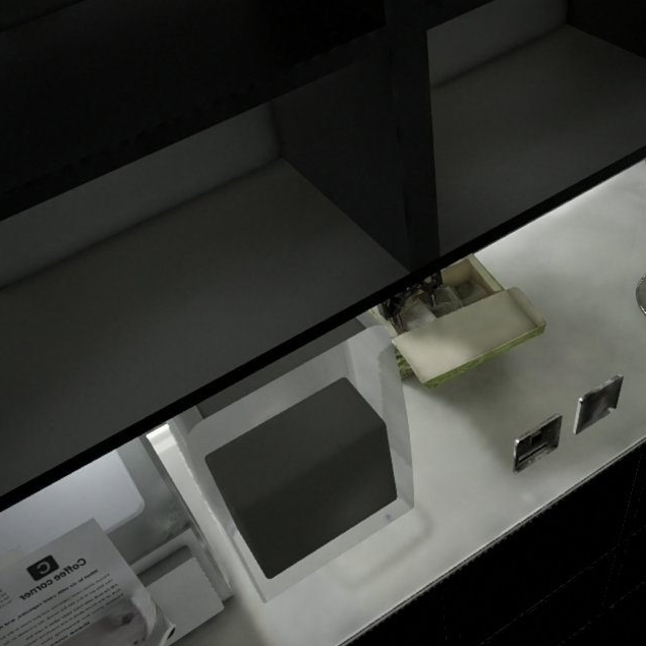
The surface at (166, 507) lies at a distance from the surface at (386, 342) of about 48 cm.
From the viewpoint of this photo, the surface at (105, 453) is 68 cm away.
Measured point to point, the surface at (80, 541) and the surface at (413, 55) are 53 cm apart.
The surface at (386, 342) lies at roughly 83 cm from the camera.
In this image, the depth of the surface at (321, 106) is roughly 75 cm.
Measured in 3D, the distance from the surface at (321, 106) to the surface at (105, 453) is 39 cm.
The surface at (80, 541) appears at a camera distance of 73 cm.
